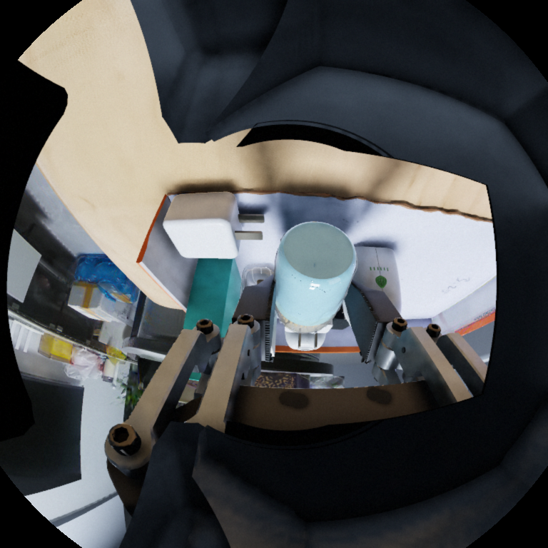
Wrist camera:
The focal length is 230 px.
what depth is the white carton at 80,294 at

77.5 cm from the camera.

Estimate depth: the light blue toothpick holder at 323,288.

Looks like 9.4 cm.

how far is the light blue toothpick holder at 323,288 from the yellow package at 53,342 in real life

Estimated: 139.3 cm.

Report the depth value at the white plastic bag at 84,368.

Close to 93.5 cm.

